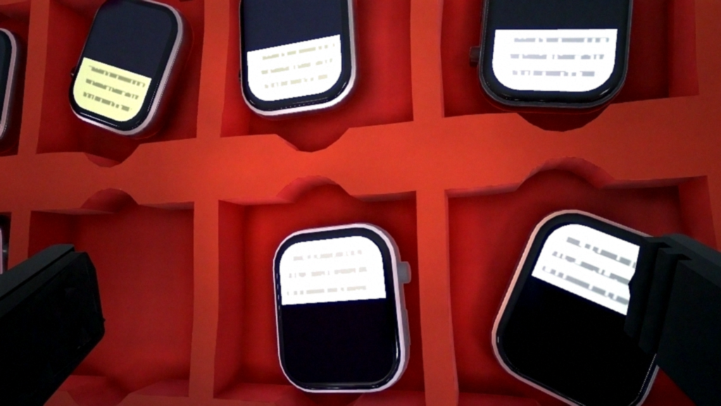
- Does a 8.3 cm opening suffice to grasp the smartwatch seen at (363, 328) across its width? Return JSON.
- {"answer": true}
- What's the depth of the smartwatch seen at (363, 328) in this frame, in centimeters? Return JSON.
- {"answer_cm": 13.6}
